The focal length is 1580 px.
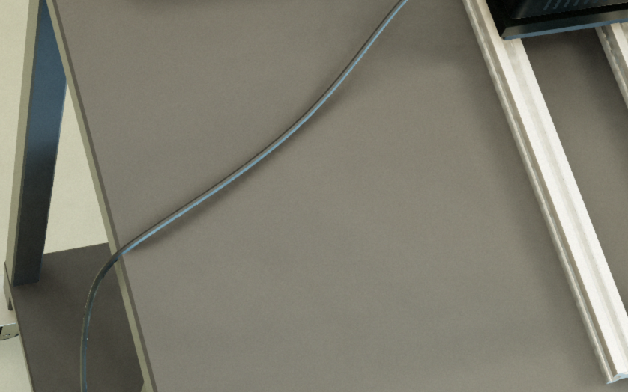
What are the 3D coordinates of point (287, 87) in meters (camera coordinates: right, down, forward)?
(-0.016, -0.066, 0.970)

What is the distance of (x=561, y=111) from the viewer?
1005 millimetres

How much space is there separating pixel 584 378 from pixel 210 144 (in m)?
0.260

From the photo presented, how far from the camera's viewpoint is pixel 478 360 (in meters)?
0.914

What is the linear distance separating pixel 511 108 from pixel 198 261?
228 mm

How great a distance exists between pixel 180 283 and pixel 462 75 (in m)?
0.236

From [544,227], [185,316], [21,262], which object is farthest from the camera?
[21,262]

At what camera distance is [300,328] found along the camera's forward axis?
2.952 ft

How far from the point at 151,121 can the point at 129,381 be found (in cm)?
59.7

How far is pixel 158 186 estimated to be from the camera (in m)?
0.922

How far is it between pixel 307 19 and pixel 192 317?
0.218m

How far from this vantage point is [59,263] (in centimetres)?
152.8

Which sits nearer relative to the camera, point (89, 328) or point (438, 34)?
point (438, 34)

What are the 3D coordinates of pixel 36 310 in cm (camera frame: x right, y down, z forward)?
(-26.3, 10.9, 150.2)

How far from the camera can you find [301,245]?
0.924 metres

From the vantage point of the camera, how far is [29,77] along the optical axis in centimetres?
117.7

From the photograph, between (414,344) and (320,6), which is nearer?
(414,344)

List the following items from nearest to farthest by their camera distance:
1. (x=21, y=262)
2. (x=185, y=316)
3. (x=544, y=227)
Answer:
(x=185, y=316)
(x=544, y=227)
(x=21, y=262)

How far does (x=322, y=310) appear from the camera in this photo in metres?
0.908

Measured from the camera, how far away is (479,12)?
100.4 centimetres

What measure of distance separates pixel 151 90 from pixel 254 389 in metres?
0.196

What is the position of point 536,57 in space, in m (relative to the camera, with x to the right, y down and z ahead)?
(0.144, -0.089, 1.020)

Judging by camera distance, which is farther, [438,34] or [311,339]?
[438,34]
